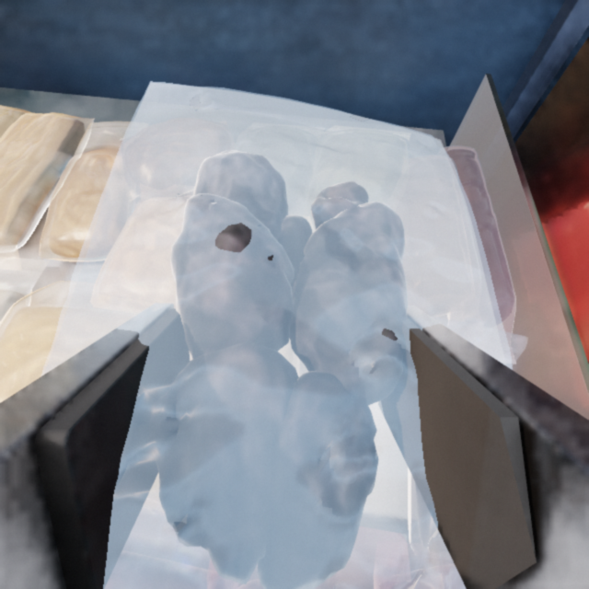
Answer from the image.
Operator: Which is nearer in depth, pixel 91,536 or pixel 118,1?
Robot: Pixel 91,536
Operator: How much distance separates the camera from pixel 404,7? Roughly is fine.
Robot: Roughly 33cm
Operator: Which is closer to the camera if you compare pixel 107,394 and pixel 450,81?
Robot: Pixel 107,394
Operator: Find the distance between pixel 60,33 and the camera. Roughly is fine.
Robot: Roughly 38cm
Operator: How far back from the lens is pixel 418,125? Roughly is fine.
Robot: Roughly 43cm
Operator: In three-dimensional space, how far apart are pixel 107,394 and pixel 118,1? Roughly is fine.
Robot: Roughly 48cm
